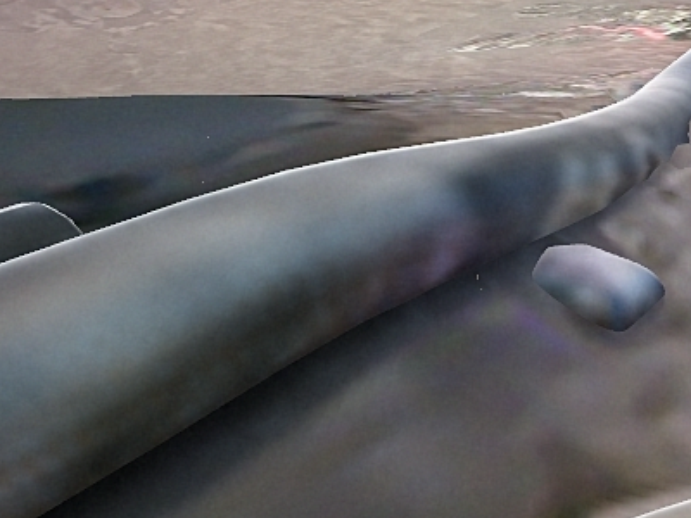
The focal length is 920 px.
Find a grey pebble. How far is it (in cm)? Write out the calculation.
Position in the image: (588, 285)
Opposite edges: (544, 253), (647, 310)
Span in the image = √((647 - 544)² + (310 - 253)²) = 118 px
Actual span ≈ 2.3 cm
Depth = focal length × actual span / span in the image = 920 × 2.3 / 118 = 17.9 cm
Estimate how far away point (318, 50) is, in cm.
59.3
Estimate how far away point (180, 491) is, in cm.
11.5
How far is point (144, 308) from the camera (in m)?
0.113
